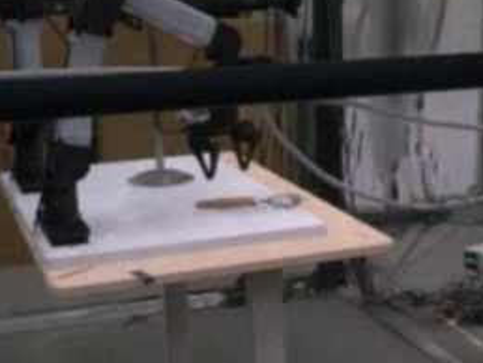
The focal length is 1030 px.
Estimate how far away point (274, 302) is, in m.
1.91
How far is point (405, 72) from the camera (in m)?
1.12
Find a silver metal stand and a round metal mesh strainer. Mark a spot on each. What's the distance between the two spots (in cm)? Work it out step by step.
Silver metal stand: pixel (167, 176), depth ≈ 224.4 cm
Round metal mesh strainer: pixel (248, 203), depth ≈ 200.0 cm
Difference in the image plane ≈ 20.7 cm
Depth difference = 224.4 − 200.0 = 24.4 cm
Total distance = √(difference in the image plane² + depth difference²) = √(20.7² + 24.4²) = 32.0 cm
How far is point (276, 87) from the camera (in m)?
1.06
